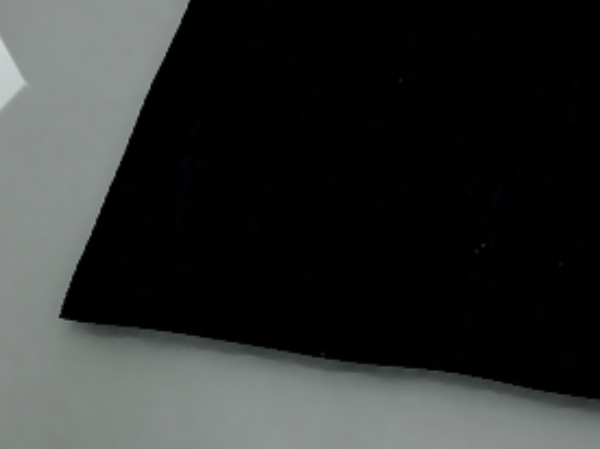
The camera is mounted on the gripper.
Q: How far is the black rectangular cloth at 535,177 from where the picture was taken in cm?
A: 26.4 cm
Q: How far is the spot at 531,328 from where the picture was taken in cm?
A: 24.3 cm
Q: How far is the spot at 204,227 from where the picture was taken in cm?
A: 33.2 cm
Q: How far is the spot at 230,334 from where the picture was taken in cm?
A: 29.9 cm
